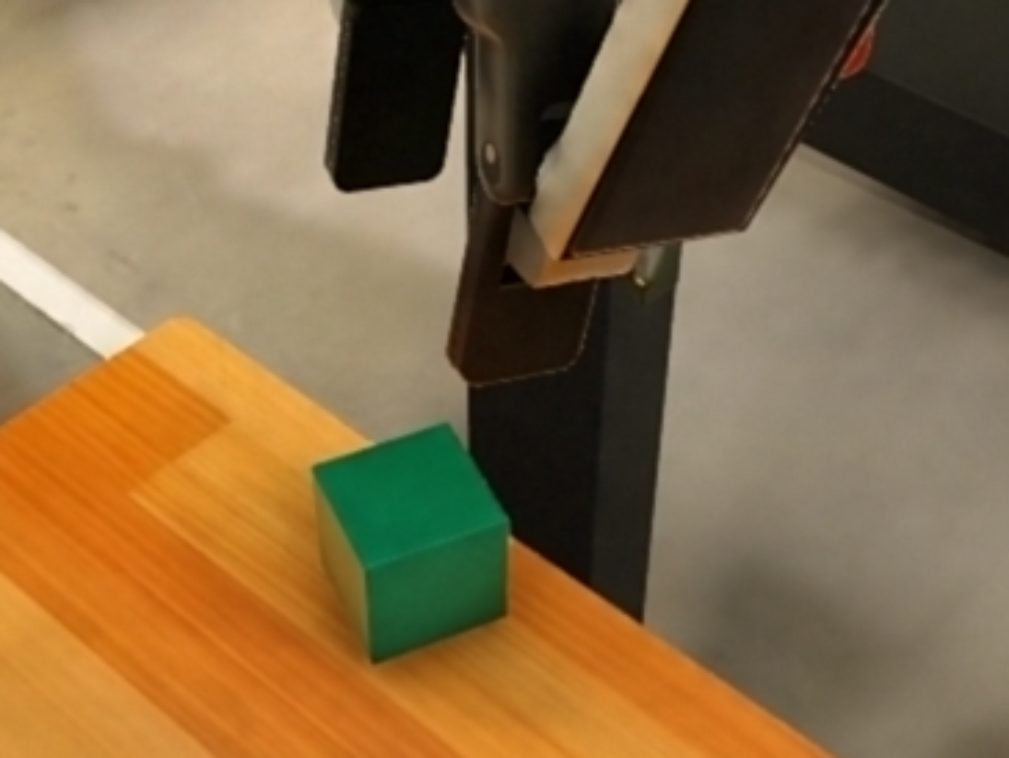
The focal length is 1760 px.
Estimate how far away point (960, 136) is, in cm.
122.6
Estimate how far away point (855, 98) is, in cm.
127.4
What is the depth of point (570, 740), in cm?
33.0
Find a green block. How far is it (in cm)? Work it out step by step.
Pixel: (424, 582)
Edge pixels: (378, 442), (449, 638)
Size in the image = sqrt((449 - 378)^2 + (638 - 442)^2) = 208 px
True size: about 4.1 cm
Depth = focal length * true size / size in the image = 1760 * 4.1 / 208 = 34.7 cm
